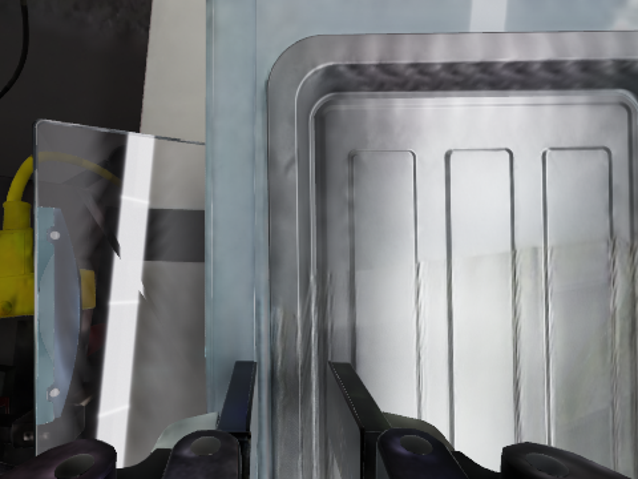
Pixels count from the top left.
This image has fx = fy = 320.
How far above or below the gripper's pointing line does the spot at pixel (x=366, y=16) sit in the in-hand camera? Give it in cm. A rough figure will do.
Up 12cm.
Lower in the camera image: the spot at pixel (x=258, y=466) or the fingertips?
The spot at pixel (x=258, y=466).
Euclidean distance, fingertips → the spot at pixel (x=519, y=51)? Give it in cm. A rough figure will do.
13cm.
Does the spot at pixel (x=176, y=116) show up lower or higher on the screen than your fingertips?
Higher.
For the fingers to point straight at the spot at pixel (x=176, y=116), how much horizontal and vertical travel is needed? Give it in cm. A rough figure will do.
Left 10cm / up 17cm.
